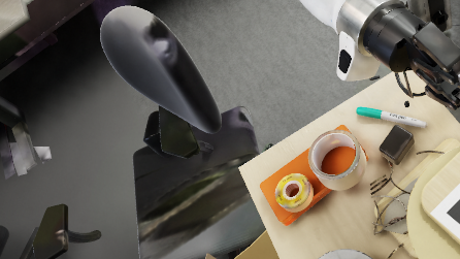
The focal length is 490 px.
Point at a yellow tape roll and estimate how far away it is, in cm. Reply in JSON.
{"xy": [300, 182], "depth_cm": 86.9}
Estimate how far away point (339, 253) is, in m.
0.791
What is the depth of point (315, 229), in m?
0.877
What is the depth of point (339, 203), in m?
0.882
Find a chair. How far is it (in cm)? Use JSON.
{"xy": [176, 158], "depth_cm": 166.0}
